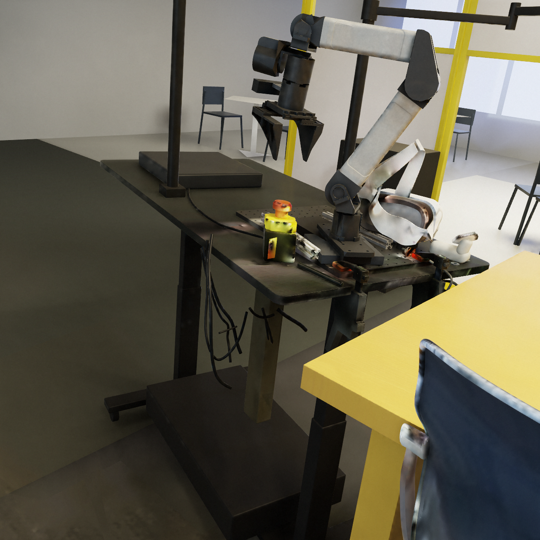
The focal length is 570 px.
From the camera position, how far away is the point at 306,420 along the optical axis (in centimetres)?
233.2

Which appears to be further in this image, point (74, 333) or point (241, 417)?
point (74, 333)

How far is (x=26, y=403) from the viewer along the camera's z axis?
2.252m

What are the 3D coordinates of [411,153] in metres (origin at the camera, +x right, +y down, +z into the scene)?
(0.314, -0.257, 1.255)

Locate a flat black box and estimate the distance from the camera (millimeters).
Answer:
[228,174], 1745 millimeters

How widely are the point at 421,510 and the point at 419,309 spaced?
1.478ft

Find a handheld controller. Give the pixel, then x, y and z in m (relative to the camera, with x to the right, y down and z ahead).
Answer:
[463,248], at (0.444, -0.050, 1.301)

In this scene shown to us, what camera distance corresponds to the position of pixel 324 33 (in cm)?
109.8

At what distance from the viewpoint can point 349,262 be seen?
113.9 cm

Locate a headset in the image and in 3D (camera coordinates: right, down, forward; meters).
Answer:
(408, 224), at (0.309, -0.103, 1.269)

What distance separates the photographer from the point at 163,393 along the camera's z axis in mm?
2068

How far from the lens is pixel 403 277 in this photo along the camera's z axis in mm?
1191

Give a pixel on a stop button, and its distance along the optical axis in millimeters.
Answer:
[281, 222], 1169 millimeters

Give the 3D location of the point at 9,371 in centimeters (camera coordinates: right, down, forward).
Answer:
(-112.1, 43.7, 244.2)

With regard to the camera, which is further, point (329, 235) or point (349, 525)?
point (349, 525)

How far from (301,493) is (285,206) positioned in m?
0.830

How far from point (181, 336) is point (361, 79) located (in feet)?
3.822

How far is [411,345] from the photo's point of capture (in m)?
0.915

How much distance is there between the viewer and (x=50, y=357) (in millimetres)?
2579

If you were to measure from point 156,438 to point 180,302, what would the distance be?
0.519 metres

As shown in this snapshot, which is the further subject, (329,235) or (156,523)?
(156,523)
